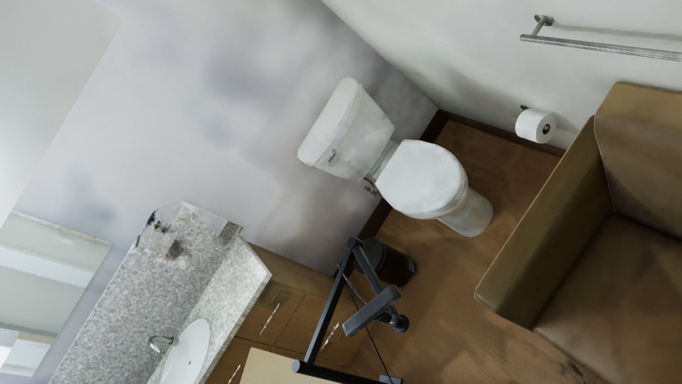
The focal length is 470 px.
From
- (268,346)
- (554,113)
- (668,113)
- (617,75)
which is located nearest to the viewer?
(668,113)

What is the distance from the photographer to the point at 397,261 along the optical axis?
2.554 m

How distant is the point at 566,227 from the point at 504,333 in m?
0.856

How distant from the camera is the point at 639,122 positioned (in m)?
1.216

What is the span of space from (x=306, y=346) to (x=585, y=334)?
4.682 feet

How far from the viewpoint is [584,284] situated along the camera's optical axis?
60.00 inches

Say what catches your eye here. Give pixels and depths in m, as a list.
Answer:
- toilet paper roll (533, 121): 1.812 m

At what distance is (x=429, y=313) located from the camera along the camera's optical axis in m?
2.452

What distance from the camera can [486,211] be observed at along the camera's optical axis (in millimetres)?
2413

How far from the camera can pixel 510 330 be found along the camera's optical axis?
212.1 centimetres

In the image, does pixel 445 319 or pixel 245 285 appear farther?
pixel 445 319

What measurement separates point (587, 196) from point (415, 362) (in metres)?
1.324

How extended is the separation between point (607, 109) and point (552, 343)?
0.766m

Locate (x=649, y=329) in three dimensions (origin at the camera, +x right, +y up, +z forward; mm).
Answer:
(891, -397, 1345)

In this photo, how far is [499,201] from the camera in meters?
2.435

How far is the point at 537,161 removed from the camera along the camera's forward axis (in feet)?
7.793

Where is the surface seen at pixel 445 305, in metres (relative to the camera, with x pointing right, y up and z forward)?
(0.538, -0.586, 2.406)

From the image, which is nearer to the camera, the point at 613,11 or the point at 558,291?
the point at 613,11
